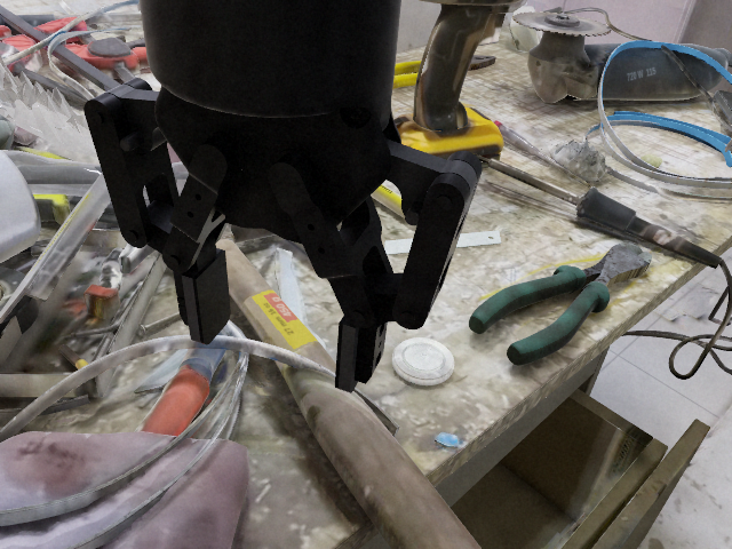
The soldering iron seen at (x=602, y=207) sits 55 centimeters from the camera.
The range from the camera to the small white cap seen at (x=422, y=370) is 40 centimeters.
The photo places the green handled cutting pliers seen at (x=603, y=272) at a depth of 48 centimeters.
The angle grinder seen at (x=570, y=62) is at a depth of 73 centimeters.
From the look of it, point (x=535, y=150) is 66 centimeters from the camera.
